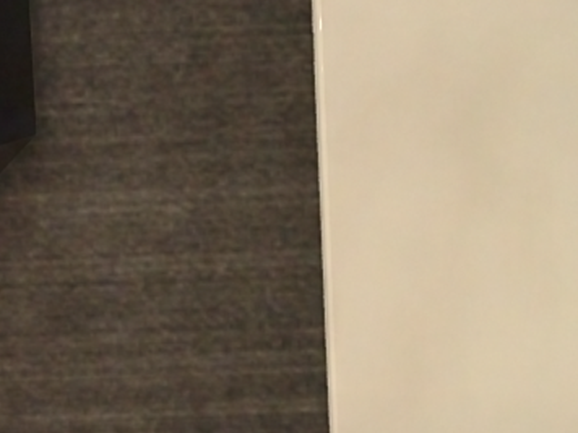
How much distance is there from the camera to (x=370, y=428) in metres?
0.236

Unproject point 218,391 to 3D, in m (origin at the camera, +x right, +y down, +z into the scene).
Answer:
(-0.055, 0.136, 1.057)

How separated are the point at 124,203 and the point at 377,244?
82.2 centimetres

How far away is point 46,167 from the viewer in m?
1.042

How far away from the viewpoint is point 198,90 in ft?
3.365

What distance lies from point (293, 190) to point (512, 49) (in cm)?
80.6

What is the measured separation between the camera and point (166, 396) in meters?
1.060

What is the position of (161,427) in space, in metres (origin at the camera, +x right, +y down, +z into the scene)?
(-0.099, 0.164, 1.064)

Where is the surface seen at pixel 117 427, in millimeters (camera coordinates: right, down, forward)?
(-133, 164, 1066)

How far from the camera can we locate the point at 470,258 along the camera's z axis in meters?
0.231

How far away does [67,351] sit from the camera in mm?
1061

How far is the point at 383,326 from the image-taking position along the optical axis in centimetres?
23.4

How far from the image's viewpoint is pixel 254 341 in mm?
1049

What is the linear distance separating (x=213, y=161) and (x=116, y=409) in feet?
0.685

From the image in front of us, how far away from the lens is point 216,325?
1.049 metres
